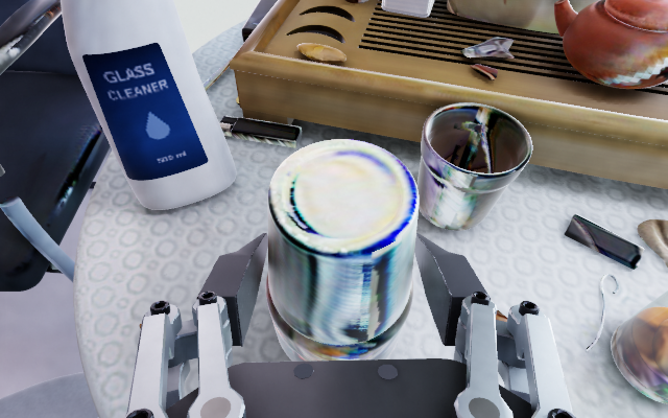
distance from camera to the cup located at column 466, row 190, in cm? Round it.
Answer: 26 cm
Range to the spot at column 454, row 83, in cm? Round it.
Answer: 31 cm
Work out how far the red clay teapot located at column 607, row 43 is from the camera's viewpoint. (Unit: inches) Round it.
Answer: 11 in
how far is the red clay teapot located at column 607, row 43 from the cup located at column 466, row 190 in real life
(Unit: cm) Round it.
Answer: 15 cm
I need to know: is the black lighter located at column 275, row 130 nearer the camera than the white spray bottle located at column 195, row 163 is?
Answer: no
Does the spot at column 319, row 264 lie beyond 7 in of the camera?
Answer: no
